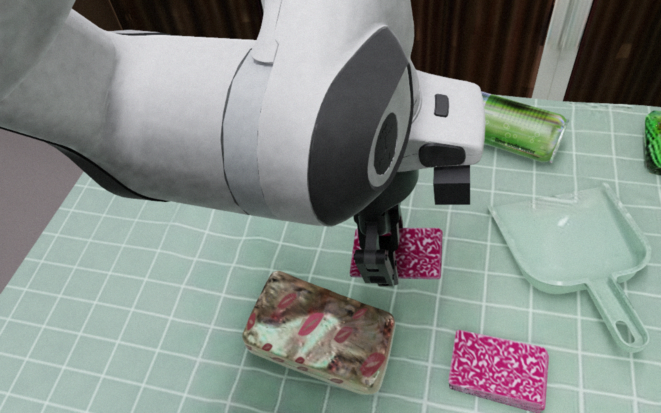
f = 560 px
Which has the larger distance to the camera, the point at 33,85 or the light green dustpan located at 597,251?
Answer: light green dustpan located at 597,251
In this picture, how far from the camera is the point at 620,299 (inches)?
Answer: 22.2
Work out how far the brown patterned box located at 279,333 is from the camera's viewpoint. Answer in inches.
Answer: 22.4
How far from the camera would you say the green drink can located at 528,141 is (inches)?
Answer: 26.4
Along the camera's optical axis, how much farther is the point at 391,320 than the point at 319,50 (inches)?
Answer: 11.8
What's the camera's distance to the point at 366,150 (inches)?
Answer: 10.5
